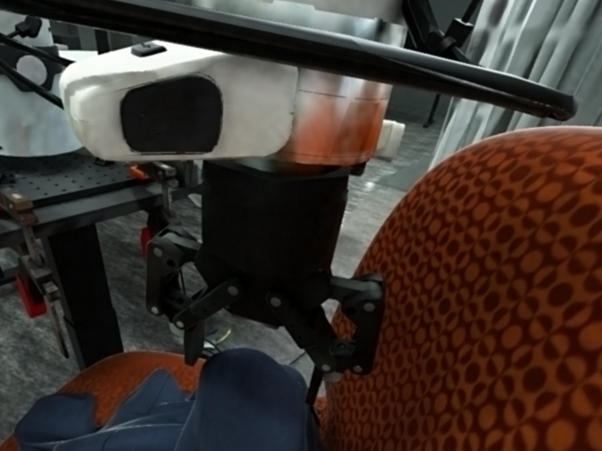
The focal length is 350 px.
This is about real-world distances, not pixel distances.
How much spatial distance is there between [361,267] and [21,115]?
51.9 cm

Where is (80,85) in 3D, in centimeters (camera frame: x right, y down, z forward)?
(-6.5, -3.9, 10.3)

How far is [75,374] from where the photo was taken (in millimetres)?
1006

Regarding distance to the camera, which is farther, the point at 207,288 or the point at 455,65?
the point at 207,288

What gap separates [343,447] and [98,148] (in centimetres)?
31.4

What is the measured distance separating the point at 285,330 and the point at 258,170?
51.40 inches

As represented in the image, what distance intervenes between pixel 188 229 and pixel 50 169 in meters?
1.487

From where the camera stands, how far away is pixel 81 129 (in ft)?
0.329

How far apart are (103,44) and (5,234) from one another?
625mm

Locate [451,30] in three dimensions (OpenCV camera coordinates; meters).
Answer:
(0.040, -0.052, 0.116)

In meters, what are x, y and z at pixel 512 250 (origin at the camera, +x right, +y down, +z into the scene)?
(0.118, 0.019, 0.217)

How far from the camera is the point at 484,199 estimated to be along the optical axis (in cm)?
25.5

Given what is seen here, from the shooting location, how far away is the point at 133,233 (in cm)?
186.9

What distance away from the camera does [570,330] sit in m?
0.156

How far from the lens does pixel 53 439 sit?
0.389 m

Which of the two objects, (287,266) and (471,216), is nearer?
(287,266)

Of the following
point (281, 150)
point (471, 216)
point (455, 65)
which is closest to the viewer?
point (455, 65)

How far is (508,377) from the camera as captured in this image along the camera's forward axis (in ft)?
0.563

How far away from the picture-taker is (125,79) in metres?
0.102

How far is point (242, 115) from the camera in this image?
12.1 cm

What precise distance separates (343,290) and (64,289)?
1.881ft

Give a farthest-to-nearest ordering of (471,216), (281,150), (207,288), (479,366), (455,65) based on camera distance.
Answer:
(471,216), (207,288), (479,366), (281,150), (455,65)
